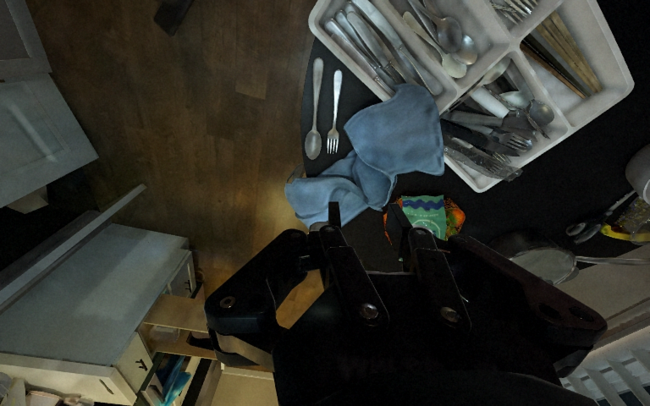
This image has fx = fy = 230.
| the white cutlery tray near [600, 46] camera range | 14.8 in |
| viewer distance to the spot at [273, 9] | 37.6 in |
| distance between the blue towel near [391, 128] and the white cutlery tray near [600, 46] | 13.7 in |
| which nearer the grey fork near [478, 128] or the scissors near [582, 235] | The grey fork |
| Euclidean the grey fork near [478, 128]–the scissors near [582, 235] | 19.7 in |
